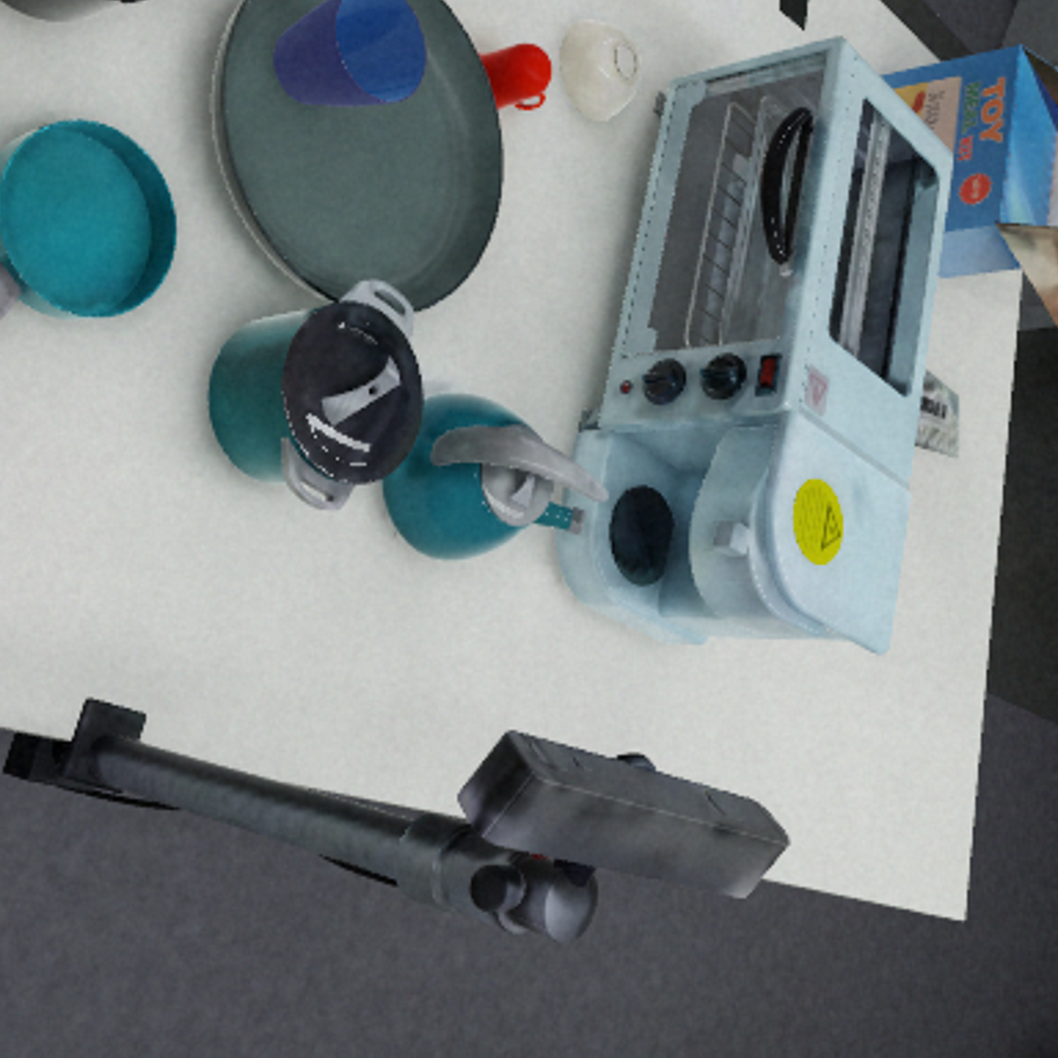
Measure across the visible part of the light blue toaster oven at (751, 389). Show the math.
Actual span ≈ 46.6 cm
Endpoints: (716, 636), (800, 47)
Apparent span = √((800 − 716)² + (636 − 47)²) = 595 px
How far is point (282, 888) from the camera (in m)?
1.945
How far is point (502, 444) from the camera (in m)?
1.012
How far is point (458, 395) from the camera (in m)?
1.094
